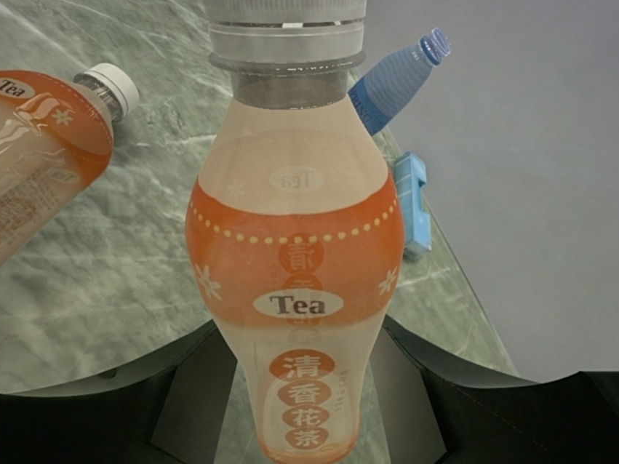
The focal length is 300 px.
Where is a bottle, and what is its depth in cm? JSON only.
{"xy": [302, 334], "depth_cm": 8.2}
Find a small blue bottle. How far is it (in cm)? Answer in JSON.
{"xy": [368, 102], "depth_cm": 35.4}
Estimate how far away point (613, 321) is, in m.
0.426
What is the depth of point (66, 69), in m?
0.222
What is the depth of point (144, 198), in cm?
22.6
